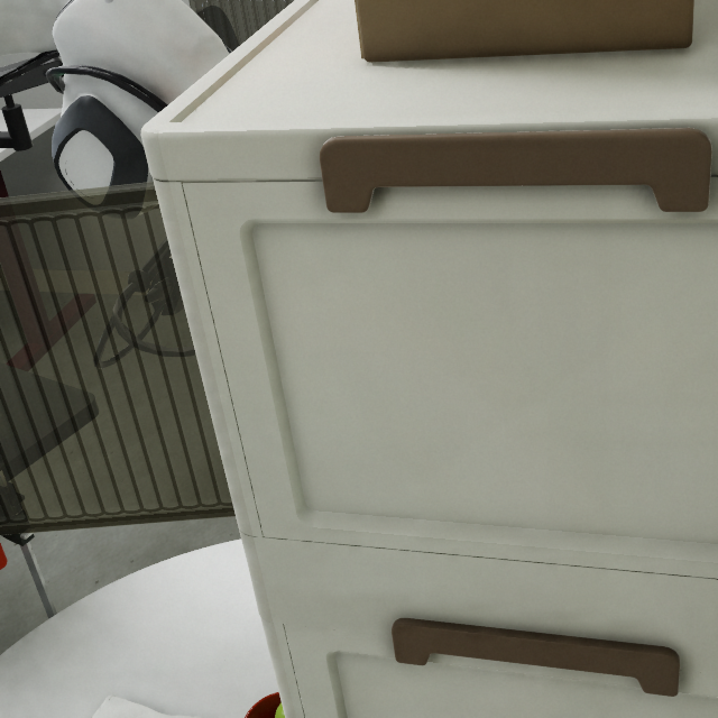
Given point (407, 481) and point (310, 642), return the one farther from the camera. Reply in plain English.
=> It's point (310, 642).
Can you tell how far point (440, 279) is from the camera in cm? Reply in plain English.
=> Roughly 42.9 centimetres from the viewpoint.
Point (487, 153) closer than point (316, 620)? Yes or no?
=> yes
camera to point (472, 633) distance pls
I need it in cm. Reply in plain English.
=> Roughly 52.5 centimetres.
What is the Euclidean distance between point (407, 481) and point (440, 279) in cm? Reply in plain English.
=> I get 11.5 centimetres.
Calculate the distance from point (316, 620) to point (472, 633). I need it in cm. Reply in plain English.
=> Best guess: 8.9 centimetres.
